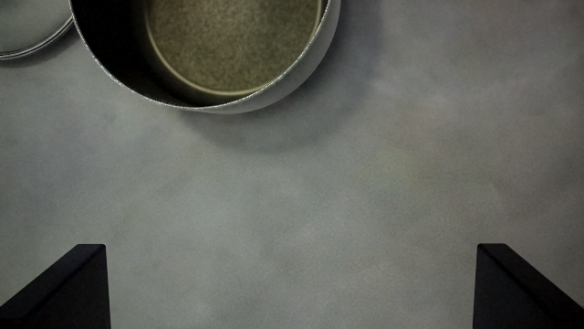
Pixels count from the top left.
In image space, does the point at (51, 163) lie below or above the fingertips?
Above.
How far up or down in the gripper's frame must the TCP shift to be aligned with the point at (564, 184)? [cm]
Down 2.1 centimeters.
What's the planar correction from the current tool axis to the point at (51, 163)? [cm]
Left 18.9 centimeters and down 1.5 centimeters.
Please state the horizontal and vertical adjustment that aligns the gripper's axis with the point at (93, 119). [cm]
Left 15.3 centimeters and up 1.9 centimeters.
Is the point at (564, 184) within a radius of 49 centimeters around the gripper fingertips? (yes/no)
Yes.
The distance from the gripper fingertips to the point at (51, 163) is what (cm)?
About 32.6 centimeters.
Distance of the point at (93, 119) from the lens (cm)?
About 38.9 centimeters.
